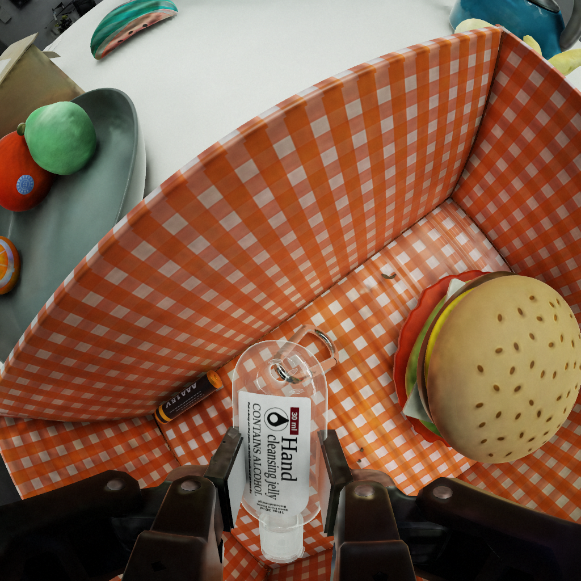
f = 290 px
- does the green toy fruit @ <53, 137> fall within 50 centimetres of gripper tips
Answer yes or no.
- yes
- Report fingertip-to-battery @ <162, 416> range. Use a full sentence.
- Right now, the battery @ <162, 416> is 7.5 centimetres from the gripper tips.
